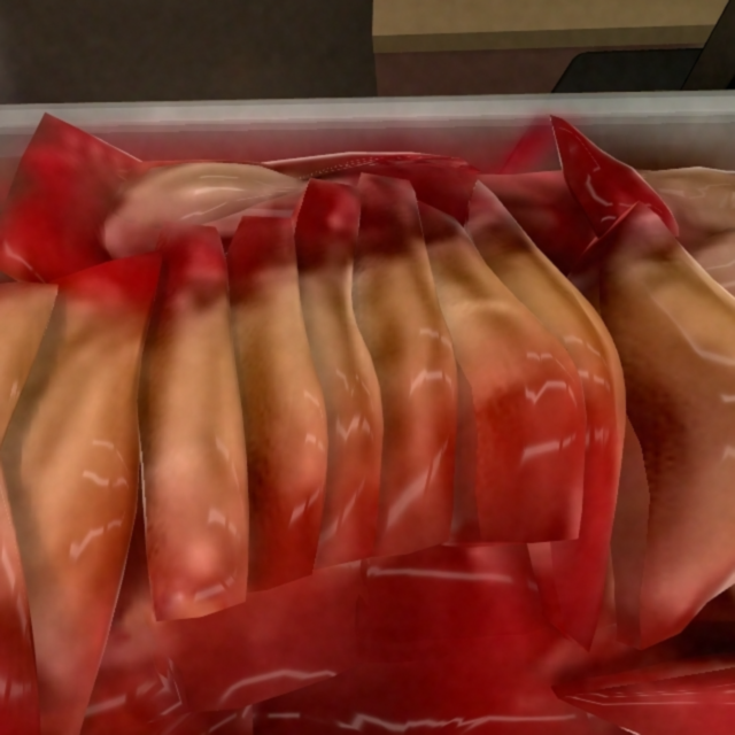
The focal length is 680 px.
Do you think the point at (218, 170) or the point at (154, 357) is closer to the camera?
That's the point at (154, 357).
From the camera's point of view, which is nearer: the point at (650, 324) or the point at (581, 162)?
Looks like the point at (650, 324).
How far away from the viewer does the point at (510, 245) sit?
I'd estimate 164 millimeters.
